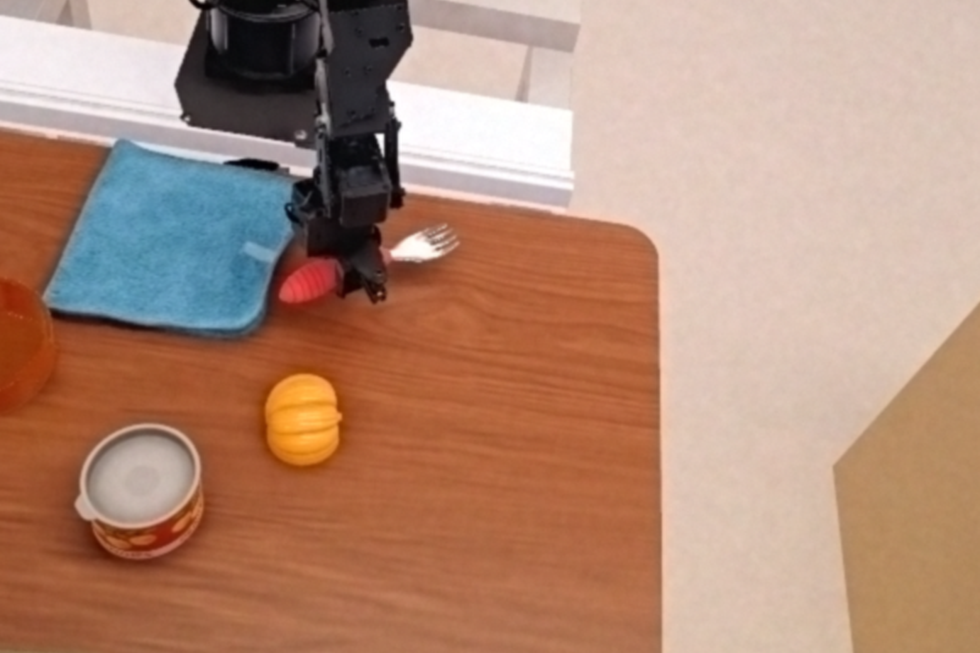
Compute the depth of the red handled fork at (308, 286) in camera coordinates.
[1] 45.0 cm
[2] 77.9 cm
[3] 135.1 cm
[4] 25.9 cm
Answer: [2]
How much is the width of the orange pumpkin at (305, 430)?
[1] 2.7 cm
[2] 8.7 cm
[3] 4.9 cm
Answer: [3]
